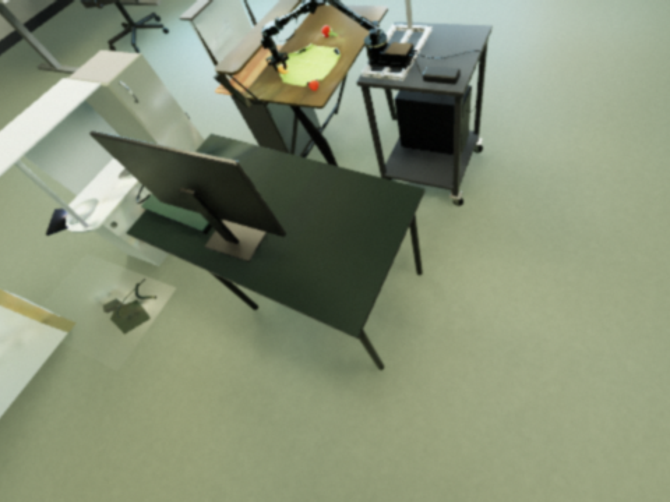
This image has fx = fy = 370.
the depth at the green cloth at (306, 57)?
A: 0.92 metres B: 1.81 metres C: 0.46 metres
B
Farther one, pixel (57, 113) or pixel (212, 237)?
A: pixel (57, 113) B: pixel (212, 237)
A
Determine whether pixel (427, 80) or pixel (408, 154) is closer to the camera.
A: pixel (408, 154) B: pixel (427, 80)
B
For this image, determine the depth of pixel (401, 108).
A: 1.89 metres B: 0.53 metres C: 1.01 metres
A
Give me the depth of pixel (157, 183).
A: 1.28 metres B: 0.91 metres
A
